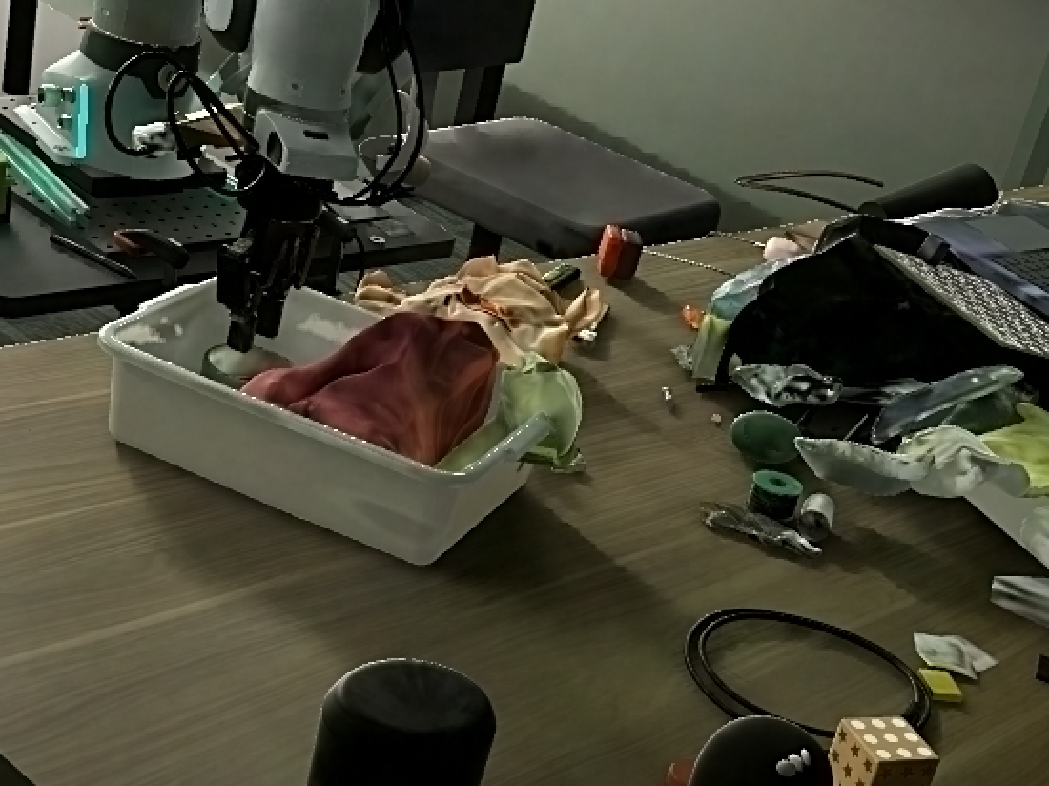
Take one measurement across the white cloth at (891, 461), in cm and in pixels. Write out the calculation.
Actual span ≈ 19.9 cm
Edge pixels: (806, 461), (1018, 461)
Apparent span = 1018 − 806 = 212 px
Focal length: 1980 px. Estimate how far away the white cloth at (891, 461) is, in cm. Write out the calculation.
Distance = focal length × actual span ÷ apparent span = 1980 × 19.9 ÷ 212 = 185.9 cm
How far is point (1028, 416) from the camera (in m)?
2.055
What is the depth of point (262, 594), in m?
1.546
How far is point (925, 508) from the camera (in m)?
2.001
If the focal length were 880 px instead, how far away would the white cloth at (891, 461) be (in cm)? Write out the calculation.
Distance = focal length × actual span ÷ apparent span = 880 × 19.9 ÷ 212 = 82.6 cm
